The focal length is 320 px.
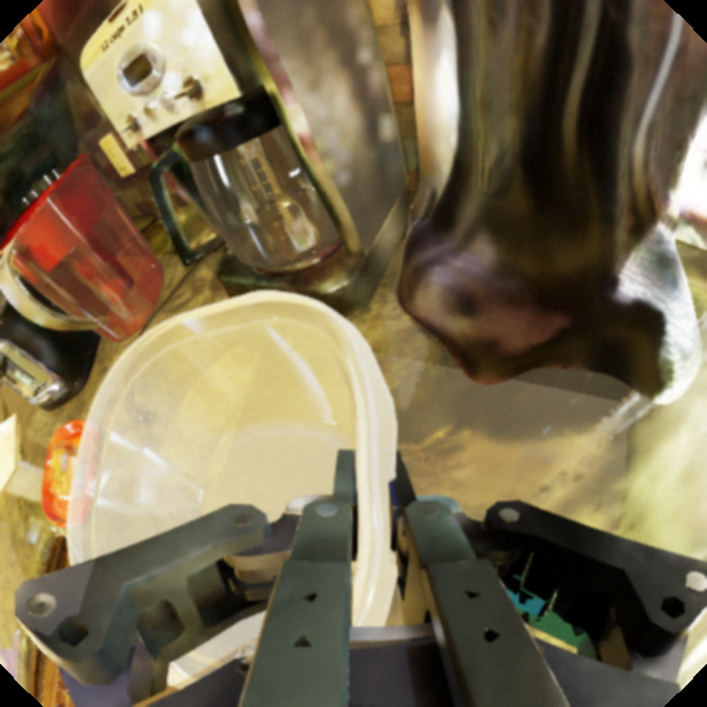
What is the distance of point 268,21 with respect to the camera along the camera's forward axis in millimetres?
111

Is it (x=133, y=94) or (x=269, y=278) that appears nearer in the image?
(x=133, y=94)

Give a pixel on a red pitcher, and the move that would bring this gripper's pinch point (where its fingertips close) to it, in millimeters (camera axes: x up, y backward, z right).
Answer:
(55, 243), offset (173, -137, -355)

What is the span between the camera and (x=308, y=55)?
0.150 meters

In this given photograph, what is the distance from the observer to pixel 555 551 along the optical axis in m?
0.048

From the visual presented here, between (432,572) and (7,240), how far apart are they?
1.840 ft

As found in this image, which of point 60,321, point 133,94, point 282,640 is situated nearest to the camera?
point 282,640

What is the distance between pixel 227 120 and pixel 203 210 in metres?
0.150

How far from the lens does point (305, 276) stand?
306 mm

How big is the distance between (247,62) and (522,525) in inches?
9.79

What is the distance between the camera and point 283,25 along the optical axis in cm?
12.1

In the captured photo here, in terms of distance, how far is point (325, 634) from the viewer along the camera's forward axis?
0.030 m

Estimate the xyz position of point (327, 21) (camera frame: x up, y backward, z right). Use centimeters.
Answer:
(24.6, -14.9, -1.9)

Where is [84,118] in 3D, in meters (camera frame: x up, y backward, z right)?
(0.531, -0.408, -0.606)

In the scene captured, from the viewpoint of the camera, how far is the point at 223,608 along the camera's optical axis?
0.055 m

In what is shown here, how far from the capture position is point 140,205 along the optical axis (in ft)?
2.156

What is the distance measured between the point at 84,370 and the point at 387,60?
1.951ft
